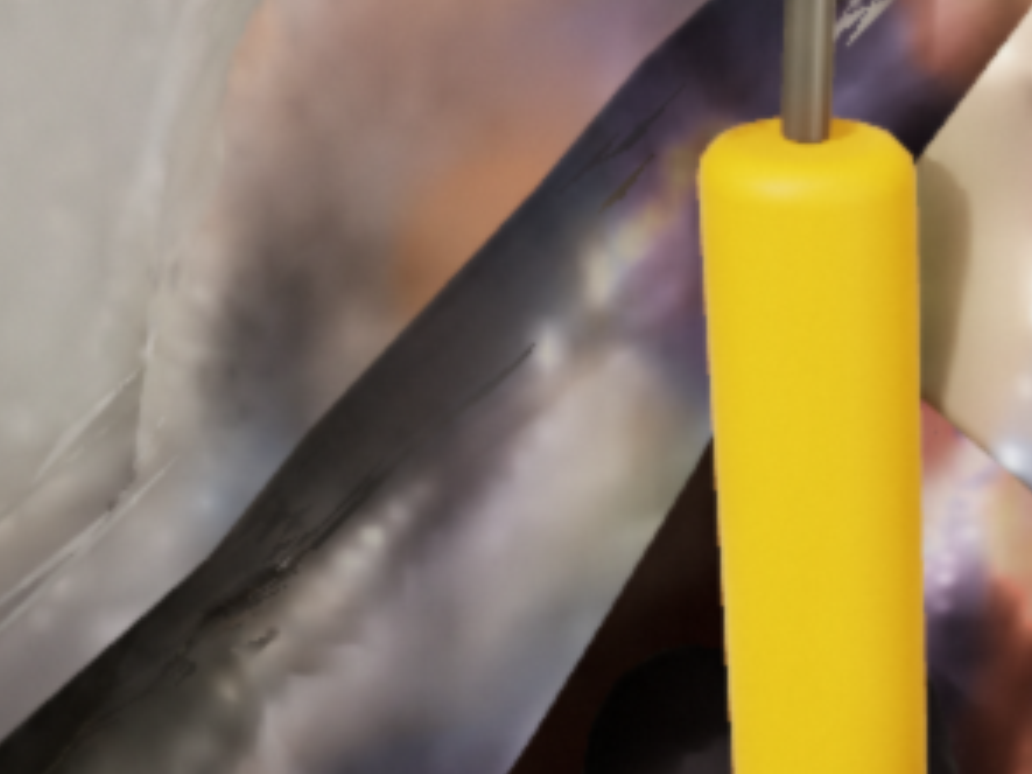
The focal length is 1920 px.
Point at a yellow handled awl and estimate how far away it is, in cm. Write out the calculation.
Location: (844, 768)
Opposite edges: (714, 420), (919, 413)
Apparent size = √((919 - 714)² + (420 - 413)²) = 205 px
Actual size ≈ 1.1 cm
Distance = focal length · actual size / apparent size = 1920 · 1.1 / 205 = 10.3 cm
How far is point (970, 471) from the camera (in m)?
0.138
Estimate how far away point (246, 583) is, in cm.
11.0
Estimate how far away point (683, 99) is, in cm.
10.6
